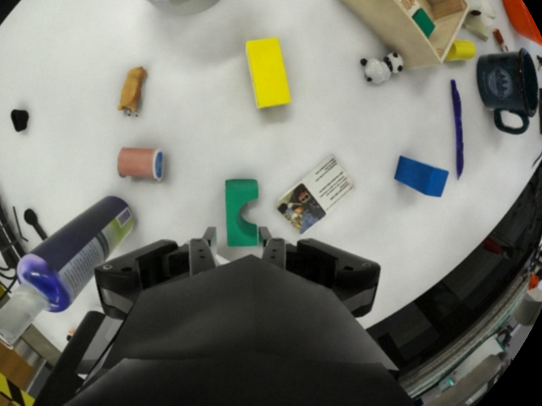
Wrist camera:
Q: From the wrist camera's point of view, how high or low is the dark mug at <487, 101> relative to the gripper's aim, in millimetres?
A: 166 millimetres up
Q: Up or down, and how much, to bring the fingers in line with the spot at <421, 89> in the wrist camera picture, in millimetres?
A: 157 millimetres up
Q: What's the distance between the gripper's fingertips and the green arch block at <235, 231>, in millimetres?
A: Roughly 28 millimetres
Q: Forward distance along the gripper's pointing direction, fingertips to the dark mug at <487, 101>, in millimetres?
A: Roughly 12 millimetres
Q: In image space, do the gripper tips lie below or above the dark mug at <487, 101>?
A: Below
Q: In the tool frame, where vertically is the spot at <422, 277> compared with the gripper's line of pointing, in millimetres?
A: 131 millimetres down
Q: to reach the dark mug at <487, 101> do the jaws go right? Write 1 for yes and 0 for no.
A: 1
